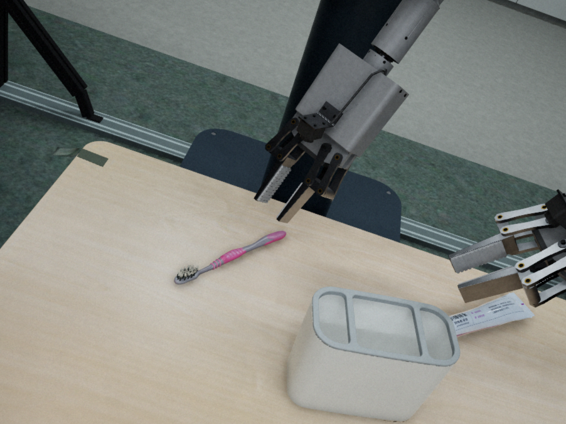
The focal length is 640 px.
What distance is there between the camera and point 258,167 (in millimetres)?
1527

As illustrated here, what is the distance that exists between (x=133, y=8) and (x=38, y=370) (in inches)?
85.05

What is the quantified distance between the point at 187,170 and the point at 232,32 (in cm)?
182.6

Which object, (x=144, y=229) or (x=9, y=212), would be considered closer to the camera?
(x=144, y=229)

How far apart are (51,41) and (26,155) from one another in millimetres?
323

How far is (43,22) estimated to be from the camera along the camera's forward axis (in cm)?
225.7

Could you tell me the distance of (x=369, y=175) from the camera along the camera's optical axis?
6.908 feet

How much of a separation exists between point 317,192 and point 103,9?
2006mm

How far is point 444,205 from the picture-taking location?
6.873 feet

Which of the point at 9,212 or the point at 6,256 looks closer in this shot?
the point at 6,256

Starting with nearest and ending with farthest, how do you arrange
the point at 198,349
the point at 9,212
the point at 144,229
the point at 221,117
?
the point at 198,349 < the point at 144,229 < the point at 9,212 < the point at 221,117

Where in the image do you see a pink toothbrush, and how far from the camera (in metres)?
[181,280], 0.748 metres

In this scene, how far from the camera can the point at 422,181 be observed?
216.6 centimetres

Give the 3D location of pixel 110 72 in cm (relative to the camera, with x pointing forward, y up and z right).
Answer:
(213.9, 46.3, -57.2)

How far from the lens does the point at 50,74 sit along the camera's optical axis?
6.678 feet

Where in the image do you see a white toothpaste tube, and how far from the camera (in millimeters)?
[493,318], 823 millimeters

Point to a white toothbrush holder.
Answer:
(336, 344)

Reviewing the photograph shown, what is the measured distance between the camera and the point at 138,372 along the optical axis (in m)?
0.654

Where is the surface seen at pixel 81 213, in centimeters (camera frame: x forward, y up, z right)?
(79.7, -0.2, -24.8)

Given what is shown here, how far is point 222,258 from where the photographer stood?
2.587ft
